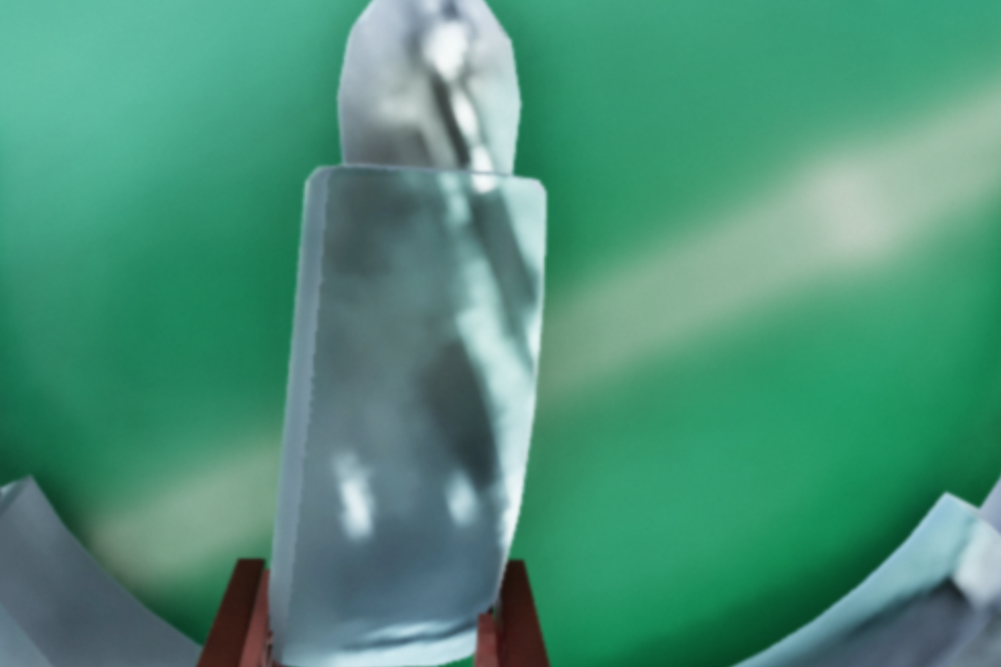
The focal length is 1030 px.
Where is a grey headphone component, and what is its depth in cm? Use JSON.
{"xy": [396, 373], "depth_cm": 11.5}
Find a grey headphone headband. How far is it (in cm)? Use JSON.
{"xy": [979, 563], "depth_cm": 14.9}
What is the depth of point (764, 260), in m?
0.154
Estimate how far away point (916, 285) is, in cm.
15.5
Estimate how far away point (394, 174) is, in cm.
11.2
